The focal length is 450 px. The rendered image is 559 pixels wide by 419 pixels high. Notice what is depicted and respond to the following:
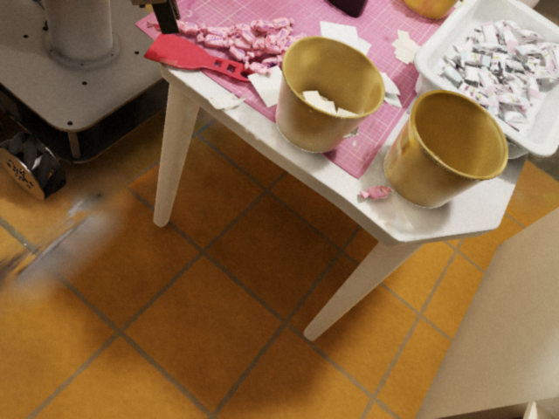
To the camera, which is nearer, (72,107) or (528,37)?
(528,37)

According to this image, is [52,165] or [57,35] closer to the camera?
[57,35]

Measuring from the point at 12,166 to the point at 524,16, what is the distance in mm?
1320

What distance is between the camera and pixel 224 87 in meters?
0.74

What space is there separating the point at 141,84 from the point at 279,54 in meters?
0.58

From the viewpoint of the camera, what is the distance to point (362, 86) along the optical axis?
71.9cm

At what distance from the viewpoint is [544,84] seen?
0.99 meters

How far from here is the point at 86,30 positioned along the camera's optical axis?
1.13m

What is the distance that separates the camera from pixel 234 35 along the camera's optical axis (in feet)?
2.61

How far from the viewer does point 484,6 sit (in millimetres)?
1020

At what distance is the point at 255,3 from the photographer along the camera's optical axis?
0.87 meters

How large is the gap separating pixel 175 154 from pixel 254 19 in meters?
0.35

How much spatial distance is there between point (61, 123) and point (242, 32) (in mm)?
599

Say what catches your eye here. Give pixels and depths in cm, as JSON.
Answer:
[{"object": "pink candy", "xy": [270, 50], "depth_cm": 76.5}, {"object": "red utensil", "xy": [175, 49], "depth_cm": 74.8}, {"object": "paper scrap", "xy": [217, 102], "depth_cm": 71.6}, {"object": "golden bucket", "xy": [326, 72], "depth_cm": 74.1}, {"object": "wrapped sweet", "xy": [468, 78], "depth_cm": 85.6}]

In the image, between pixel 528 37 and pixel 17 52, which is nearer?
pixel 528 37

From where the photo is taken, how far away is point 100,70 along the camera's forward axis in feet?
4.03

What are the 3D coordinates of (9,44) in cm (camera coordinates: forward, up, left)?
(119.2, 44.0, 71.8)

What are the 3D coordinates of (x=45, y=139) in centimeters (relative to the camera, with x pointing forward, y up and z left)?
(123.7, 19.4, 64.4)
